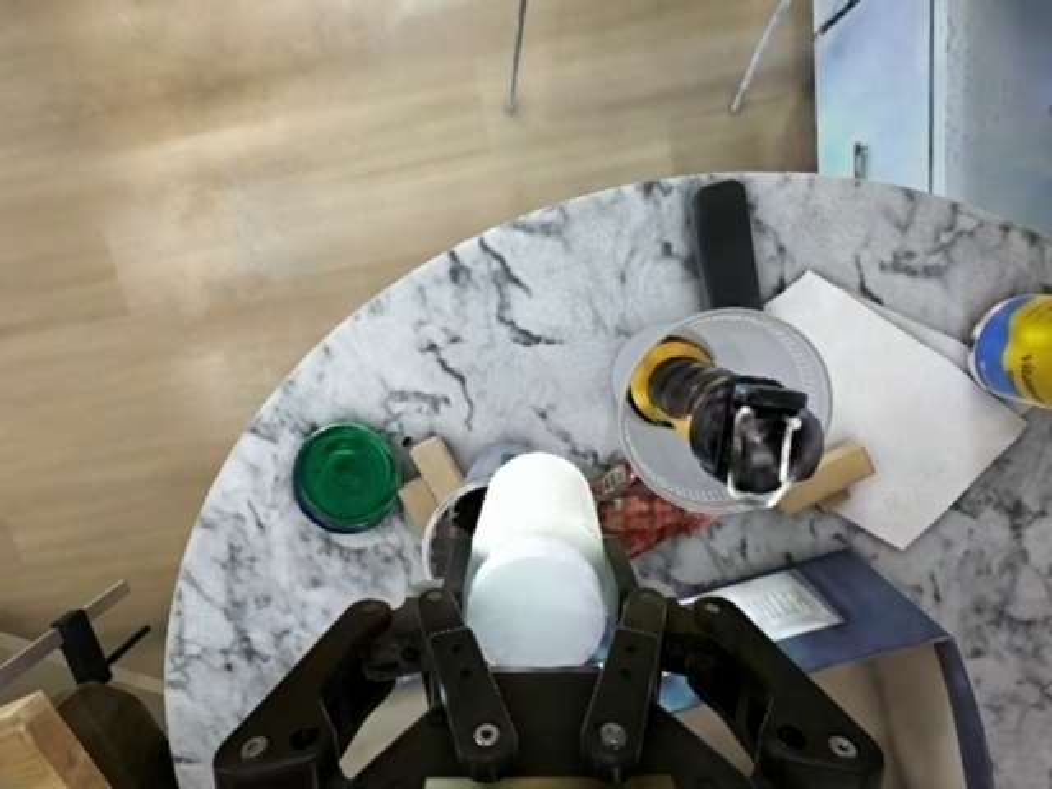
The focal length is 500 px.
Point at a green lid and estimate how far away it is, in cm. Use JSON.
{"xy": [327, 470], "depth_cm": 42.1}
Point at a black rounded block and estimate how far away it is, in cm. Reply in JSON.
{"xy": [737, 270], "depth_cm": 37.6}
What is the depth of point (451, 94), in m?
1.051
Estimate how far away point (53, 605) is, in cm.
129.9
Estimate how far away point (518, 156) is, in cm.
107.4
